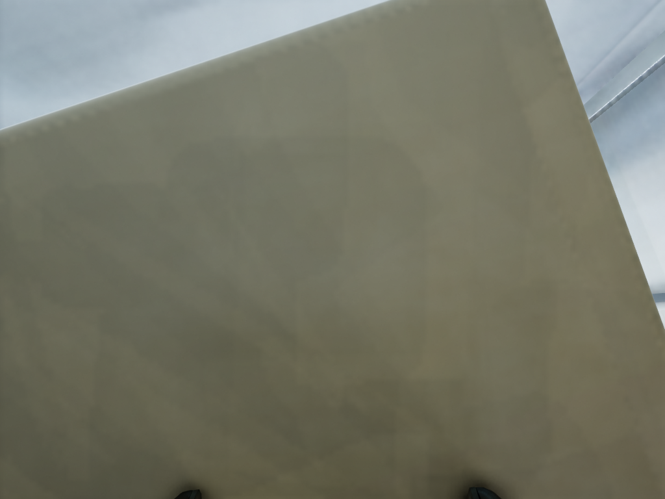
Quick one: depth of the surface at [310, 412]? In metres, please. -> About 0.092 metres
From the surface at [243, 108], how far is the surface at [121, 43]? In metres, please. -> About 0.123 metres
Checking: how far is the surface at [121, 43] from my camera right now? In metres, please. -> About 0.190 metres
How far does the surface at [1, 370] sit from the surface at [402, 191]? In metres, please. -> About 0.076 metres
